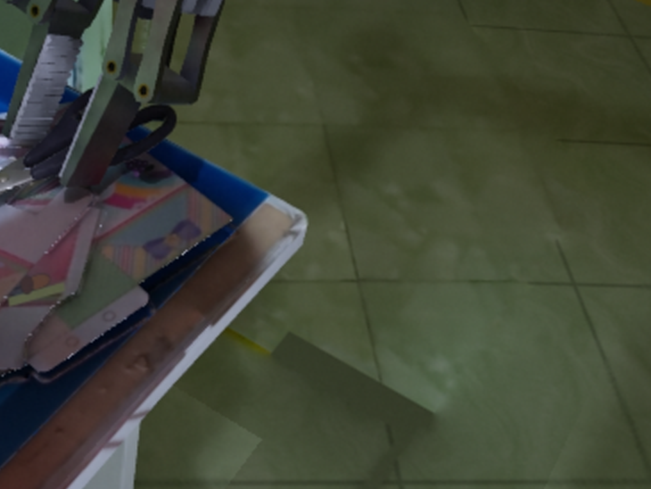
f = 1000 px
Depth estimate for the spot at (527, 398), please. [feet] 6 ft.
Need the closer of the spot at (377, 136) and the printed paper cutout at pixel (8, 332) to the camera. The printed paper cutout at pixel (8, 332).
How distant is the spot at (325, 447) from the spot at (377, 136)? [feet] 3 ft.
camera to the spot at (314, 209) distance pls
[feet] 7 ft.
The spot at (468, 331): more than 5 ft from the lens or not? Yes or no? Yes.
